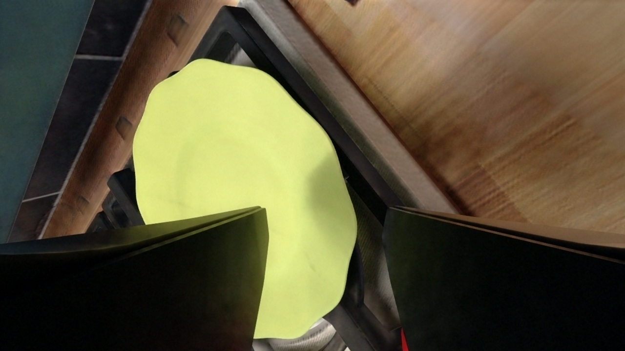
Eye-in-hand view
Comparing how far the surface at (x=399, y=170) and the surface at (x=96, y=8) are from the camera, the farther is the surface at (x=96, y=8).
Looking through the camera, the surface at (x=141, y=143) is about 13.1 centimeters away.
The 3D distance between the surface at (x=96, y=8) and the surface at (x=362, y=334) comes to 17.0 centimeters.
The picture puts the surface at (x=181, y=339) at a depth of 3.7 centimeters.
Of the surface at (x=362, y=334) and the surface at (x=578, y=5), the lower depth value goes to the surface at (x=578, y=5).
